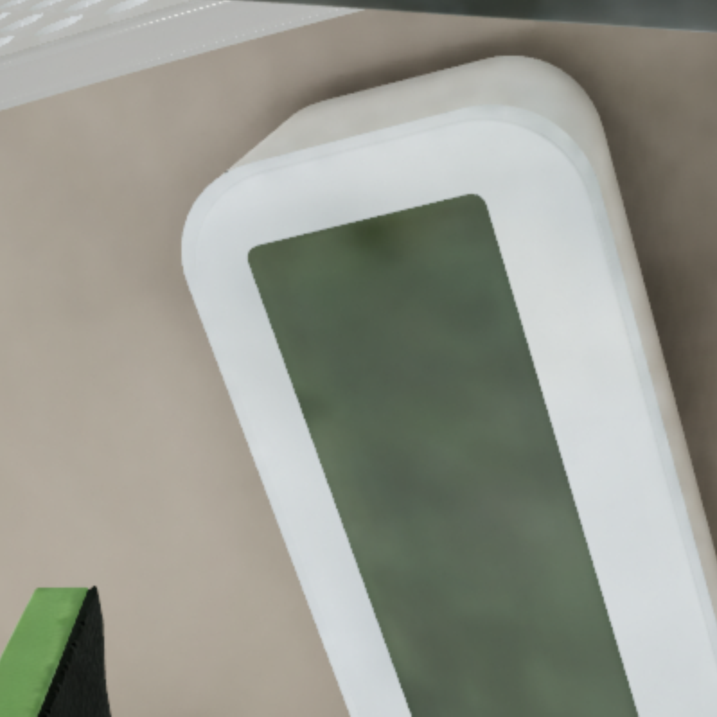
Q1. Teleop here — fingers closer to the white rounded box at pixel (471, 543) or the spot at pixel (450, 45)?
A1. the white rounded box

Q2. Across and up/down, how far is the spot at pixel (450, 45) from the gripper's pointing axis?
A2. left by 0.1 cm, then up by 5.2 cm

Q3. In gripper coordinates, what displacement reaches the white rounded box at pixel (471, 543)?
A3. right by 0.3 cm, then down by 2.9 cm, then forward by 6.8 cm

